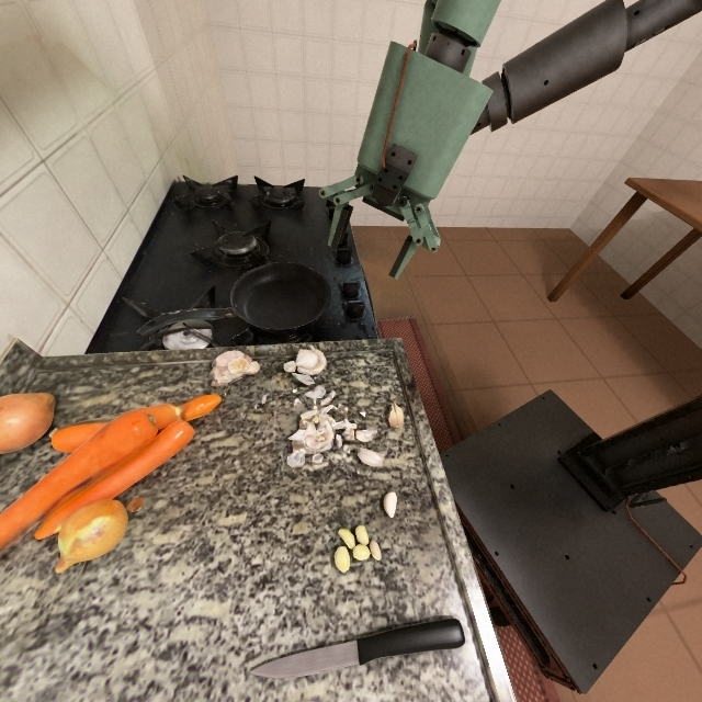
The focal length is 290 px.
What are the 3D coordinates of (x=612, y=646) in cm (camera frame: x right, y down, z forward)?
(58.6, 66.2, 64.1)

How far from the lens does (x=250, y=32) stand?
4.673ft

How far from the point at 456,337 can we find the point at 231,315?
4.717ft

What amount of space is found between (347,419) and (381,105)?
1.136 ft

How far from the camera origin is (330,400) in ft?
1.325

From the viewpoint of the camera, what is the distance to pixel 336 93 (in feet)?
5.431

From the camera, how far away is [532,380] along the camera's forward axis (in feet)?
5.034

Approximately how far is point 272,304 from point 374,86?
1.832 m

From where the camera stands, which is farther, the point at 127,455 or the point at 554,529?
the point at 554,529

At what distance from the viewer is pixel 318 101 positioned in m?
1.671

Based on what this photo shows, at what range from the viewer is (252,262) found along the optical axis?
2.244 ft

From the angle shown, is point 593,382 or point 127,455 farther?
point 593,382

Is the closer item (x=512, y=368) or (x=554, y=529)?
(x=554, y=529)

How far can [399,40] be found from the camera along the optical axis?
151.9 cm

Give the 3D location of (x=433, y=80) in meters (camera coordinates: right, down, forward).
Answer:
(0.071, -0.231, 0.244)

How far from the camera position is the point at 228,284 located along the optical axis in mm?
637

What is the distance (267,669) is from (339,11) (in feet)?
7.447
